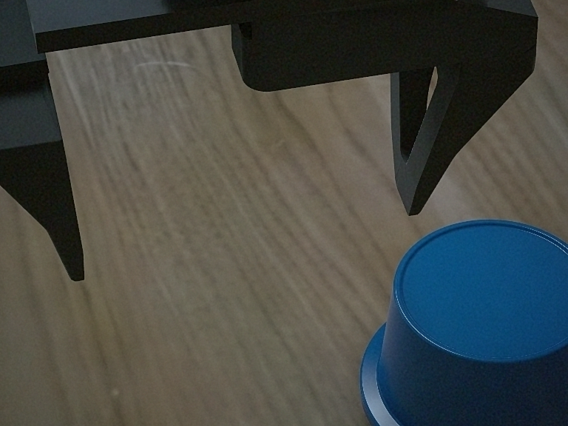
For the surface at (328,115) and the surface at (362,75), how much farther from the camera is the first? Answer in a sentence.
The range offset of the surface at (328,115) beyond the surface at (362,75) is 277 millimetres.

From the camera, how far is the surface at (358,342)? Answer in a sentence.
The camera depth at the surface at (358,342) is 671 millimetres.

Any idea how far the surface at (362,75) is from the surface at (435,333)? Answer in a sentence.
The surface at (435,333) lies at a distance from the surface at (362,75) of about 151 millimetres.

